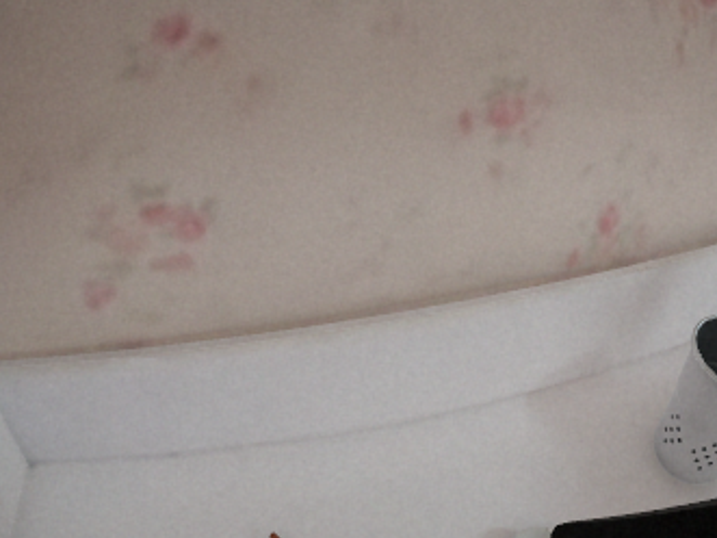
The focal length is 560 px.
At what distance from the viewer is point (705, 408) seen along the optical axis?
322 millimetres

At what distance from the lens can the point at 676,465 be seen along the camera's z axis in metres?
0.355

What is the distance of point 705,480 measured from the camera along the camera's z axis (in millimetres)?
347

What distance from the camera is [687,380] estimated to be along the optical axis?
1.114 ft

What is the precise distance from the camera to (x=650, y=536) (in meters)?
0.049

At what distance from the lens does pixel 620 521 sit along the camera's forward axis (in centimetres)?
5.4

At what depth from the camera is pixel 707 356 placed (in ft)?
1.230

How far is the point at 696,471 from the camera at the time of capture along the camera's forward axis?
344mm

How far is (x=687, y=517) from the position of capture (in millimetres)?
44
